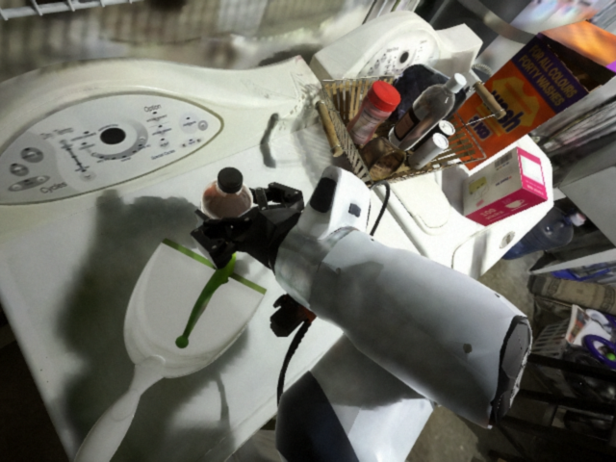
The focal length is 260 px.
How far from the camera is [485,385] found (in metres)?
0.144

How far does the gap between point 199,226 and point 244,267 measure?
6.90 inches

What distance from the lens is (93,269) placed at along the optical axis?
39.7cm

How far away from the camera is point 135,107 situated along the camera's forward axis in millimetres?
382

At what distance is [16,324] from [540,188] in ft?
3.142

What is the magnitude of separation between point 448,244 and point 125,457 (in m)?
0.711

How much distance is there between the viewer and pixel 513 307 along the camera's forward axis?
0.553 feet

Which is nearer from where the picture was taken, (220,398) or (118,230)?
(220,398)

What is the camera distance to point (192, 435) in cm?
37.3

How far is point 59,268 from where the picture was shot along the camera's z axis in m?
0.382

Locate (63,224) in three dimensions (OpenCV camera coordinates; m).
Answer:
(-0.397, -0.010, 0.402)

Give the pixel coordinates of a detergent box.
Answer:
[537,67]

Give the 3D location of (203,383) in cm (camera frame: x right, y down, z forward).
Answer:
(-16.3, 23.7, 39.8)

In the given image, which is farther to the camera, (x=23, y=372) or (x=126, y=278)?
(x=23, y=372)

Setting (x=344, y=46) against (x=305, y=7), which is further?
(x=305, y=7)

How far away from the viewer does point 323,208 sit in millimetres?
225

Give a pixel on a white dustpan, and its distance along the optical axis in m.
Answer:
[155,314], 0.405 m

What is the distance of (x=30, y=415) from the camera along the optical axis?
3.024ft

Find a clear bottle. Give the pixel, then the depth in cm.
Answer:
(416, 120), 59.7 cm

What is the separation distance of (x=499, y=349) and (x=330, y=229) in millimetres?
127

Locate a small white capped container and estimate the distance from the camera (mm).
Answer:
(430, 152), 613 mm

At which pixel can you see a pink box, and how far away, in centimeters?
(504, 178), 62.2 centimeters
